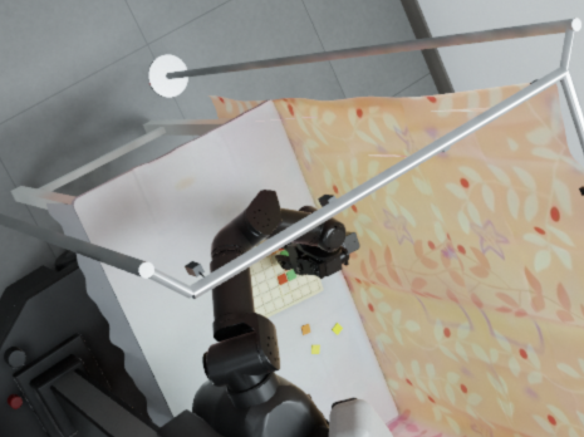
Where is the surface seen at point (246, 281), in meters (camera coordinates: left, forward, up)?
(0.093, 2.001, -0.131)

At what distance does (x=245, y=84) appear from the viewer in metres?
3.32

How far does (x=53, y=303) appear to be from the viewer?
276.4 cm

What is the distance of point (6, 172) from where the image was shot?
2.94 meters

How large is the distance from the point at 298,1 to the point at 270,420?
1888 mm

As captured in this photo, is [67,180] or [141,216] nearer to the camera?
[141,216]

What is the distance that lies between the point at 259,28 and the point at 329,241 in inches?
51.68

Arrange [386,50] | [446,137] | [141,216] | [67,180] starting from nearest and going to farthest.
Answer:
[446,137]
[386,50]
[141,216]
[67,180]

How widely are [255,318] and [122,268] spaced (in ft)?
2.00

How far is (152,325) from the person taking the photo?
2425mm

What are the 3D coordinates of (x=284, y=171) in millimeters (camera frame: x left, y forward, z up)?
(20, 2578, 125)

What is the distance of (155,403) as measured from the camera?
2.56 metres

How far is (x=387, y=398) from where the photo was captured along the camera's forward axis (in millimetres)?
2807

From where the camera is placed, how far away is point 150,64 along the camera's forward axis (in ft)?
10.31

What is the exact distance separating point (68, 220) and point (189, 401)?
0.56 meters

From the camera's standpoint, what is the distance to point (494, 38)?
1.80 m

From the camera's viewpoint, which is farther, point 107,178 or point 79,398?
point 107,178

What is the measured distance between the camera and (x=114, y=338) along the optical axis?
252.3 cm

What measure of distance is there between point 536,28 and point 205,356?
89.3 cm

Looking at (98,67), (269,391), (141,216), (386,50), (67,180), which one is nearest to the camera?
(269,391)

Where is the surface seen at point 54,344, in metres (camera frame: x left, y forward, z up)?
(0.682, 2.776, -0.363)

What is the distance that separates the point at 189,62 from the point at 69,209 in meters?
1.04

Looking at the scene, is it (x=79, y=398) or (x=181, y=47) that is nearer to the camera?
(x=79, y=398)
